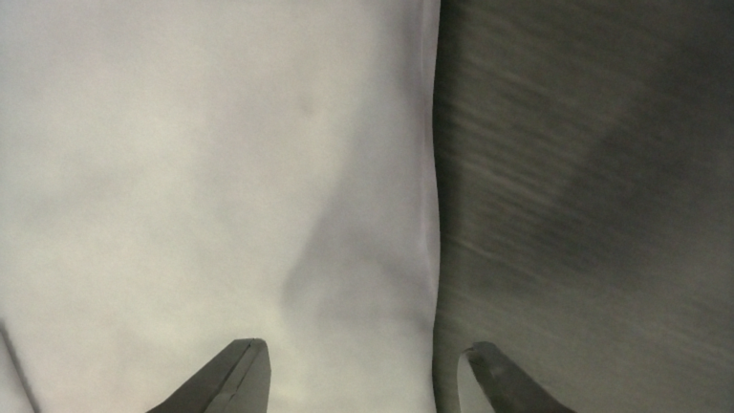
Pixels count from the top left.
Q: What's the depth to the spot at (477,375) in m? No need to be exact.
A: 0.12
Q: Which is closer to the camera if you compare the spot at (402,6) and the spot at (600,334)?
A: spot at (402,6)
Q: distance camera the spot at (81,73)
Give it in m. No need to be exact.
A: 0.14
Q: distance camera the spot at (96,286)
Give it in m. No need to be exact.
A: 0.17
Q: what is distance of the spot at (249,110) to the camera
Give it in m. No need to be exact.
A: 0.14
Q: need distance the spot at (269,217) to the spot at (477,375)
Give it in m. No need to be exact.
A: 0.05
